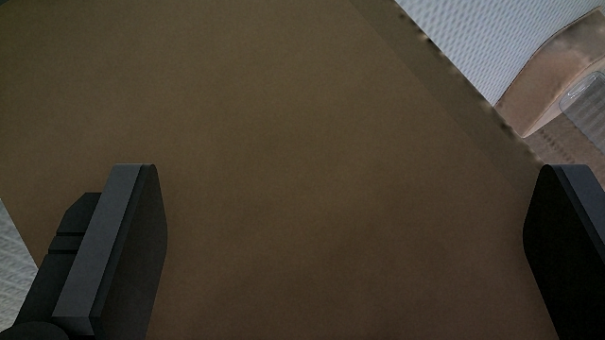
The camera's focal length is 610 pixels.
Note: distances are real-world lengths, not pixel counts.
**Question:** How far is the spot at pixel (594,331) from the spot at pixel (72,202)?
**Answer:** 0.128 m

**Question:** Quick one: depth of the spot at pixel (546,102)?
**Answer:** 0.695 m

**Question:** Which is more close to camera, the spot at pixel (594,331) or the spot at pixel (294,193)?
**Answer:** The spot at pixel (594,331)

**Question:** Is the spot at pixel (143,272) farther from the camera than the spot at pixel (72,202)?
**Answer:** No

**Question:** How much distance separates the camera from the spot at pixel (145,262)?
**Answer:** 0.107 m

